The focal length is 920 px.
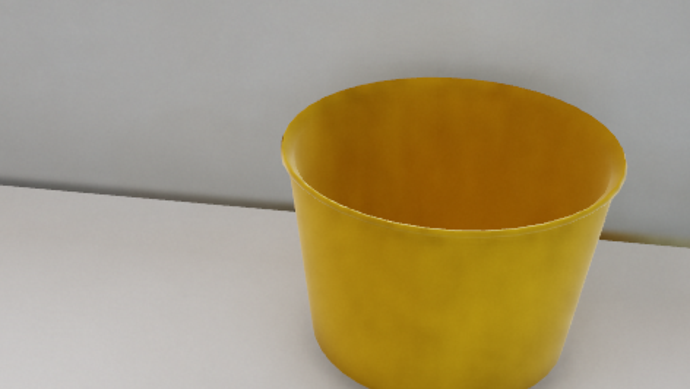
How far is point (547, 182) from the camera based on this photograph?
1.431 feet

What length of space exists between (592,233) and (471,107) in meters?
0.109

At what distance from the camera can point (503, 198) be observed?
0.457 meters

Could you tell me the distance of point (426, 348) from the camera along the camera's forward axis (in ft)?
1.198

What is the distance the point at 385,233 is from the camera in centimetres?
33.8

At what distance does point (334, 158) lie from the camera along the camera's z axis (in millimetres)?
436

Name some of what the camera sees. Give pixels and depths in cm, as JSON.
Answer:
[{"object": "yellow tub", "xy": [418, 250], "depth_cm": 33.7}]

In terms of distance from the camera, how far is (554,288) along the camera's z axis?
14.22 inches

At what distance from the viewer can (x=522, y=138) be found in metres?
0.441

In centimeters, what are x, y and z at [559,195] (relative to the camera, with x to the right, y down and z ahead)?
(9.9, 0.0, 43.1)

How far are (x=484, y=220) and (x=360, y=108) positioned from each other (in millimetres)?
87

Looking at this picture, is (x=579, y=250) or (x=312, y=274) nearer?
(x=579, y=250)

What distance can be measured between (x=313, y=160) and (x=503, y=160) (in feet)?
0.314

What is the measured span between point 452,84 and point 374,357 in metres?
0.143

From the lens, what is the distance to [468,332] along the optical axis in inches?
14.11

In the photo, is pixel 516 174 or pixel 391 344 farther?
pixel 516 174

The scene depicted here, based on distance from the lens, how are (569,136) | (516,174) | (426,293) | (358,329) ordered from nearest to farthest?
(426,293), (358,329), (569,136), (516,174)

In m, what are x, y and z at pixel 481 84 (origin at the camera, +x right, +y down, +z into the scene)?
(0.065, -0.053, 0.444)
